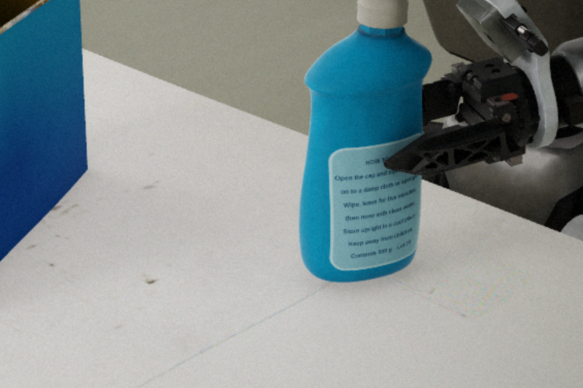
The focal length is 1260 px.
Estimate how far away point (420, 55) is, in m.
0.807
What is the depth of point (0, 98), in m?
0.881
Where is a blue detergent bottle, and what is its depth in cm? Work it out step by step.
Location: (361, 87)
Opposite edges: (359, 281), (370, 27)
Size in the image = √((370 − 359)² + (281 − 27)²) = 254 px
Physical size ≈ 17.4 cm
Depth = focal length × physical size / size in the image = 1260 × 17.4 / 254 = 86.3 cm
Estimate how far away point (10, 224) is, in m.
0.914
